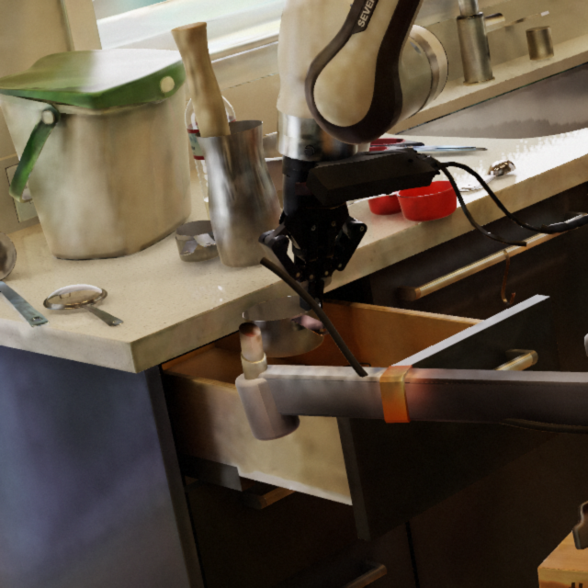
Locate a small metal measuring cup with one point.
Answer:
(198, 231)

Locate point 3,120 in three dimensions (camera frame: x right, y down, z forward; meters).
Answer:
(-0.409, -0.244, 2.495)

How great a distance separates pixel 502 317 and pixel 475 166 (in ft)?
1.844

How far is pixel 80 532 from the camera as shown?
2123 millimetres

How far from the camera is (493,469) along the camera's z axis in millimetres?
1865

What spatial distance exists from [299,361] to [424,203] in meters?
0.253

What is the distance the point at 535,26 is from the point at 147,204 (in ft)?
3.883

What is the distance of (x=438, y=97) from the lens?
2.927 metres

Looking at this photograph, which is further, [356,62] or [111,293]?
[111,293]

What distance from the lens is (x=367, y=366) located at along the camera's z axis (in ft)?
6.902

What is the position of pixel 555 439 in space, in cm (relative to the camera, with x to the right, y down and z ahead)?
(35.0, 19.5, 237.7)

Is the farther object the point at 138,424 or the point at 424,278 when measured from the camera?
the point at 424,278

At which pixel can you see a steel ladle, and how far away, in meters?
(18, 303), 2.097 meters

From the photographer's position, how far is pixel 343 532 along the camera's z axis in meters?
2.131

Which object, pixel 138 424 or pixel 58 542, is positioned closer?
pixel 138 424

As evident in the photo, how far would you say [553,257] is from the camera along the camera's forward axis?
2.340 meters

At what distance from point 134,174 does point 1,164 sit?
1.079 feet

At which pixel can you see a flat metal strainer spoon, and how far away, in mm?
[74,296], 2031 mm

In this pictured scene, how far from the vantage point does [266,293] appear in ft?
6.540

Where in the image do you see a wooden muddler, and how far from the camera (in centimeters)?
[213,101], 204.6 centimeters

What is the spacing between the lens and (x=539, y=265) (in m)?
2.323

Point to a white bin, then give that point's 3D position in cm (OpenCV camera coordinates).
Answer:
(69, 148), at (-27.8, -18.0, 219.2)
